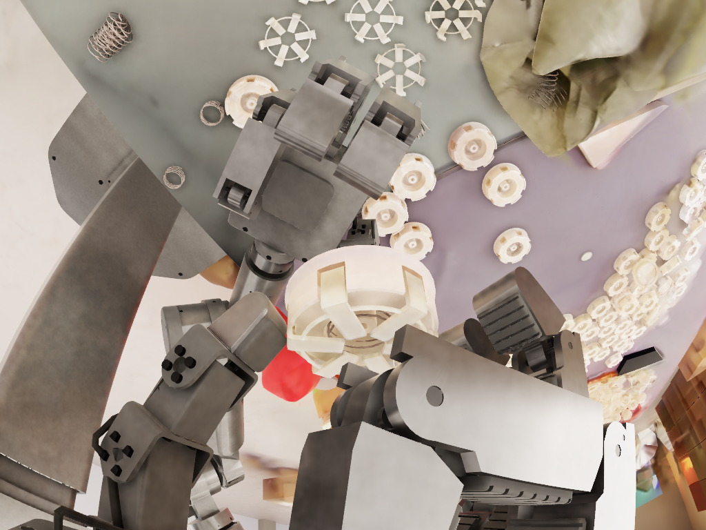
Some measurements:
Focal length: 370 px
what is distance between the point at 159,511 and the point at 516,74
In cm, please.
49.6 cm
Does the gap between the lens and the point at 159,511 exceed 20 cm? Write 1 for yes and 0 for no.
0
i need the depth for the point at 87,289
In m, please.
0.399 m
